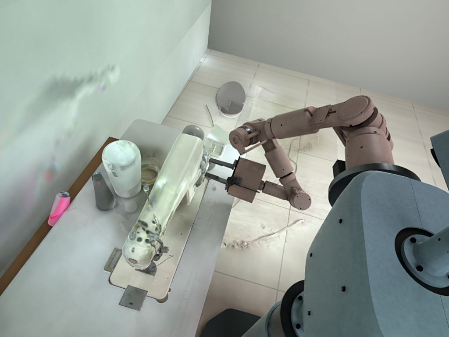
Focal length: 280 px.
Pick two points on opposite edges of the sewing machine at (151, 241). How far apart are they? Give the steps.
Actual size ≈ 60.1 cm
Opposite edges: (127, 307), (196, 125)
Size in pixels = √((196 − 127)² + (307 − 125)²) = 195 px
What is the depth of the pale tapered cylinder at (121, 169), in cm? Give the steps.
Actual size ≈ 20.3 cm
Opposite edges: (121, 140), (121, 196)
Size in pixels = 196 − 140 = 56 px
Depth = focal length × actual size ÷ size in pixels = 280 × 20.3 ÷ 56 = 101.5 cm
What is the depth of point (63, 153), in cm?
120.0
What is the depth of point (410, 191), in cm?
43.2
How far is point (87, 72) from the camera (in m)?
1.211
